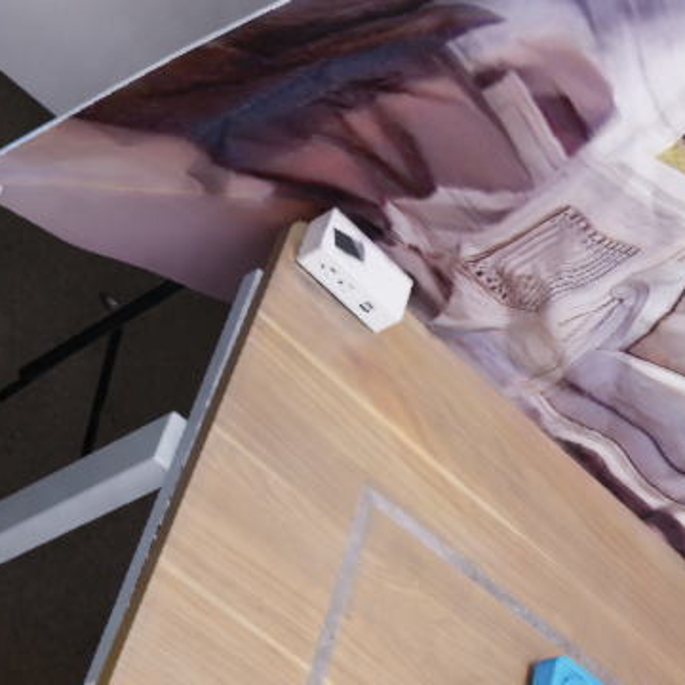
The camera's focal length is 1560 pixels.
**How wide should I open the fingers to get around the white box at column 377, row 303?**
I'd put it at 0.08 m.

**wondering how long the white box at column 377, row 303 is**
Maybe 0.15 m.

